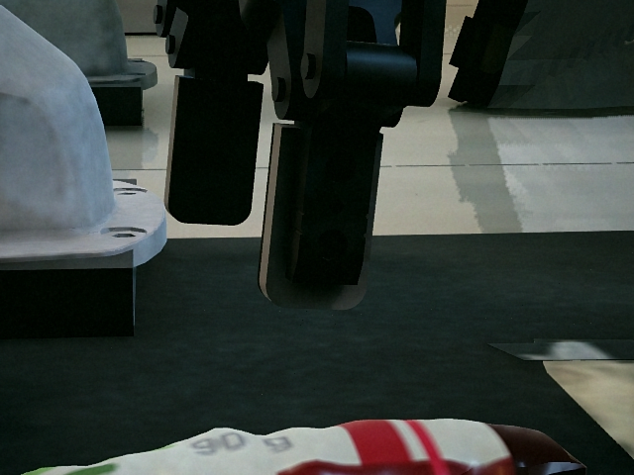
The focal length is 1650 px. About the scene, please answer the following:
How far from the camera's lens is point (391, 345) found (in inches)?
21.46

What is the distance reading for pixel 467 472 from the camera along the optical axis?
1.331 feet

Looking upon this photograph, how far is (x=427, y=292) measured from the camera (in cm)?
61.6

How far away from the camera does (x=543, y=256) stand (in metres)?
0.68

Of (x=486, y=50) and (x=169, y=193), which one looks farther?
(x=486, y=50)

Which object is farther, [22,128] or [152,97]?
[152,97]

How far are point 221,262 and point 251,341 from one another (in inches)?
4.64

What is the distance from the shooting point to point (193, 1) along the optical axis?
0.41 meters

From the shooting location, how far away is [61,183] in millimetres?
580

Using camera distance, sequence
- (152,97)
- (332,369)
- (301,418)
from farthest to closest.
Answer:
(152,97) → (332,369) → (301,418)

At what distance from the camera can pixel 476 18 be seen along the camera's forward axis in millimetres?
1140

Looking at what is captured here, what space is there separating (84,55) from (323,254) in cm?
75.3

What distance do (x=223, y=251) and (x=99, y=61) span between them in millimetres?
416

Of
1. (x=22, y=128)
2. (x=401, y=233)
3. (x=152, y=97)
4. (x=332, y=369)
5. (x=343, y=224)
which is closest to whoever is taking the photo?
(x=343, y=224)

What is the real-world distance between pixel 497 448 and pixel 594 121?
697mm

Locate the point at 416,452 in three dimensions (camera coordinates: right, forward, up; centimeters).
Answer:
(2.4, 40.6, -5.3)

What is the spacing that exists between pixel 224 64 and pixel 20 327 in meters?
0.17

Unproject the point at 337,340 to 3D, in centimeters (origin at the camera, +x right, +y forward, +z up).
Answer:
(0.7, 55.1, -3.4)

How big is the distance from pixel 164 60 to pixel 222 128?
40.42 inches

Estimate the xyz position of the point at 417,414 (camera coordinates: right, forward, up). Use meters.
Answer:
(0.029, 0.475, -0.051)

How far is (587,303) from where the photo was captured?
601 mm

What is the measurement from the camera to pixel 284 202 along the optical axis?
0.34m

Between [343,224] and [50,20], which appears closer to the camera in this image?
[343,224]
